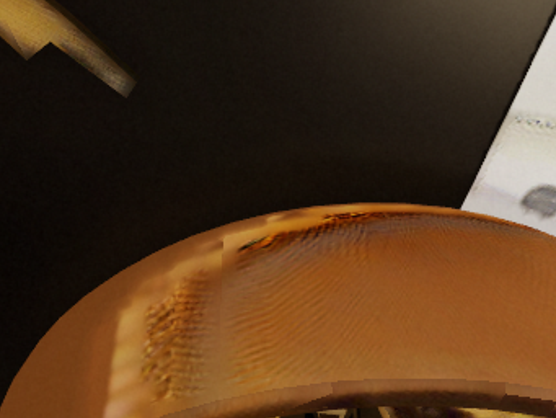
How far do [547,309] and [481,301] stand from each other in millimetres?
11

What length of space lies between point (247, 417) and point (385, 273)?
2.8 cm

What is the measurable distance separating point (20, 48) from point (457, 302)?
0.079 meters

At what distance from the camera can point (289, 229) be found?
99 millimetres

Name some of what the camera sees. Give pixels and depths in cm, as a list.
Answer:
- round brown bowl (366, 333): 8.3 cm

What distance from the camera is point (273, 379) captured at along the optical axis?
8.0cm

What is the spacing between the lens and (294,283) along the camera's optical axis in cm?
9.0

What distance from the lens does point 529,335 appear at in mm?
84

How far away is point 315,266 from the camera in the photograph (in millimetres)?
92

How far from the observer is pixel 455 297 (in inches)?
3.42

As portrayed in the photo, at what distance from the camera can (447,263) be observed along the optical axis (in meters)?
0.091

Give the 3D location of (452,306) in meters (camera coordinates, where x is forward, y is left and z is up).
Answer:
(0.086, -0.025, -0.014)

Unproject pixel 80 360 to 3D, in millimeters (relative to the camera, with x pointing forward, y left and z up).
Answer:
(99, 32, -24)

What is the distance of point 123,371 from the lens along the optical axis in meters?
0.091
